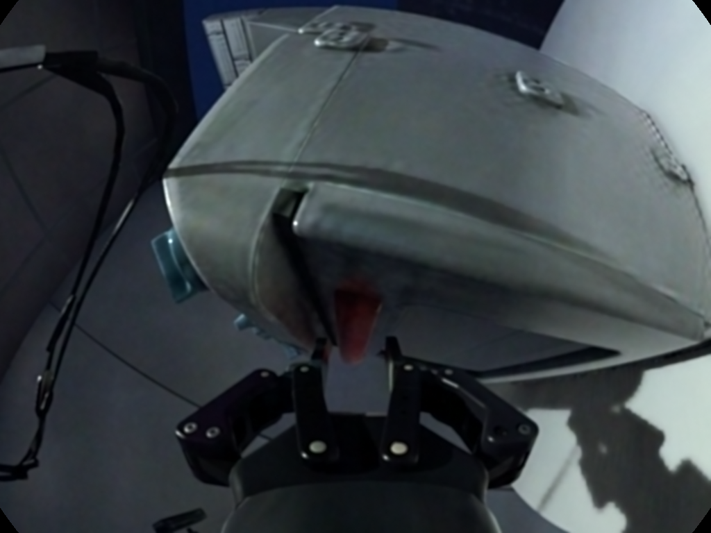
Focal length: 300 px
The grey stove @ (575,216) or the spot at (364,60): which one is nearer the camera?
The grey stove @ (575,216).
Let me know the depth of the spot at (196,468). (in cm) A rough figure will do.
8 cm.
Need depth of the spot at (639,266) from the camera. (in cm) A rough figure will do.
10 cm.
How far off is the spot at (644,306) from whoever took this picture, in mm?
92 mm.
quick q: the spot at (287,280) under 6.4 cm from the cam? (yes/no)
No.
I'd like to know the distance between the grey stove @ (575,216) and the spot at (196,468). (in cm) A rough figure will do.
19 cm.
